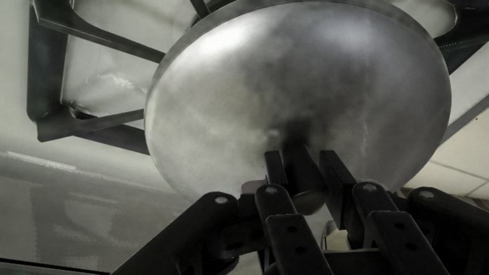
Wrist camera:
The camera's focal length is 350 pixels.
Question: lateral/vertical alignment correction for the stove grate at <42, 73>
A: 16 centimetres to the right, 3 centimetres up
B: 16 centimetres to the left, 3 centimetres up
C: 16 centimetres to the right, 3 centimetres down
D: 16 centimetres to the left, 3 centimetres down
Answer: B

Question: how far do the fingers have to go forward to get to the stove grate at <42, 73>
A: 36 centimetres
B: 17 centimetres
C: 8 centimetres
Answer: C

